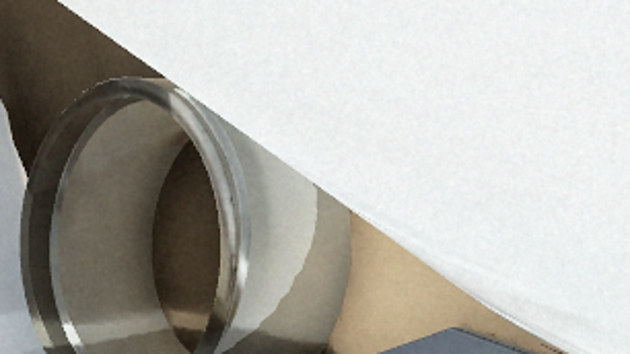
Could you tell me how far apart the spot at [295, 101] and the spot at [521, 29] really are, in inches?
approximately 0.9 inches
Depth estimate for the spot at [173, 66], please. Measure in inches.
approximately 4.4 inches
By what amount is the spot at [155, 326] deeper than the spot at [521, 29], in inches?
approximately 4.7 inches
